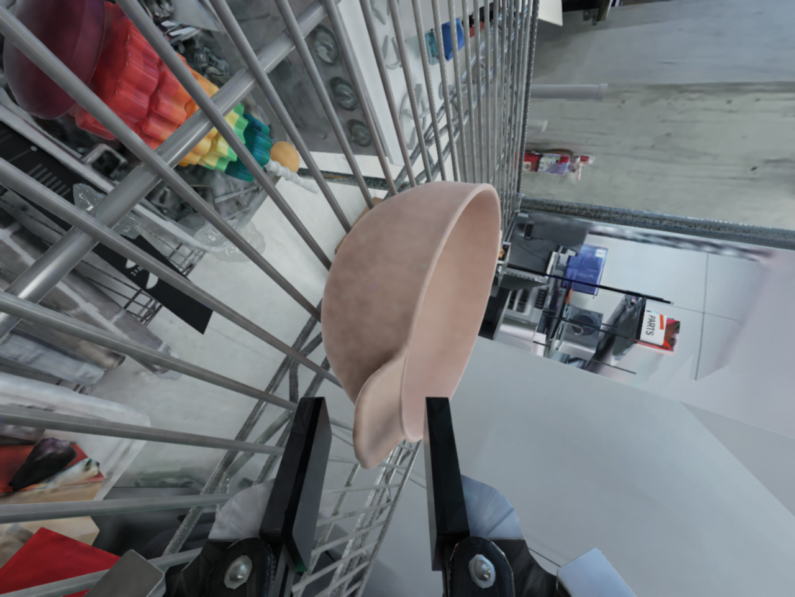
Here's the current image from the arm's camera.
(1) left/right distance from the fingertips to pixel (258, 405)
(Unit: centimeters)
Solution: Best guess: 6.6 cm to the left.
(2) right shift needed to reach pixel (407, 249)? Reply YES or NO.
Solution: YES
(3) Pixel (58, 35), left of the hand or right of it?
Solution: Looks like left.
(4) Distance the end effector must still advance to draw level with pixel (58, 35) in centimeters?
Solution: 30.0 cm or so.
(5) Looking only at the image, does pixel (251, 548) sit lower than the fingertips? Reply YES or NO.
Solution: YES.
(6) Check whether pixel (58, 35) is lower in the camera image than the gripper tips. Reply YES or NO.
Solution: NO.
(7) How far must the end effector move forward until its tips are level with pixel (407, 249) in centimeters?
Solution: I'd say 2.6 cm.
